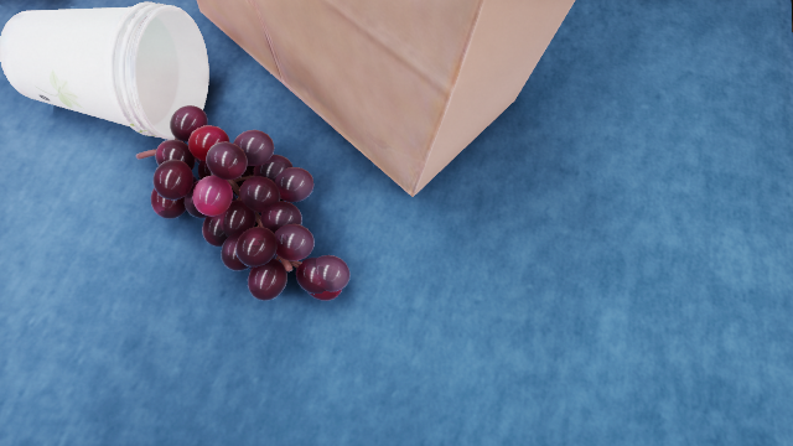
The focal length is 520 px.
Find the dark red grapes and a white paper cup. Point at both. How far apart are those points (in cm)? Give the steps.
Dark red grapes: pixel (222, 170), depth: about 27.8 cm
White paper cup: pixel (78, 40), depth: about 28.2 cm
Offset in the image plane: about 10.6 cm
Depth offset = 28.2 - 27.8 = 0.4 cm
Total distance = sqrt(offset in the image plane^2 + depth offset^2) = sqrt(10.6^2 + 0.4^2) = 10.6 cm
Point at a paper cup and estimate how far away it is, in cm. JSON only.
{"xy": [165, 52], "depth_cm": 33.9}
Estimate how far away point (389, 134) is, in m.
0.302
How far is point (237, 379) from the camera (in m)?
0.286
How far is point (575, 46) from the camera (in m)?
0.396
